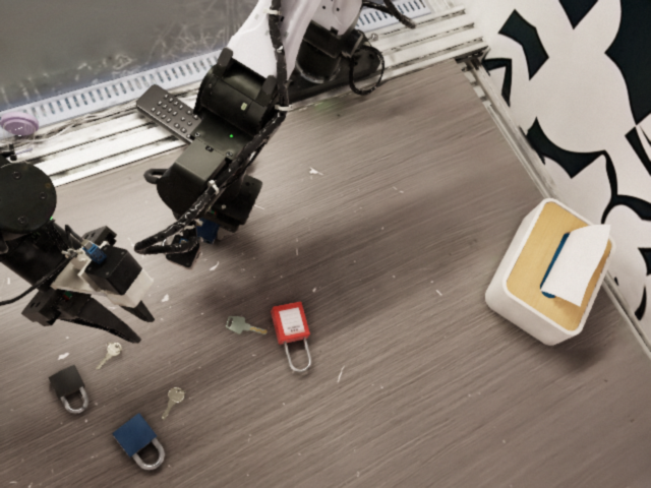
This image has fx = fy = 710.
range the tissue box located at <549, 327> to the red padlock located at <290, 327> ... 35 cm
camera-to-tissue box located at <549, 327> distance ... 95 cm
measured depth of the blue padlock located at <136, 427> ... 81 cm
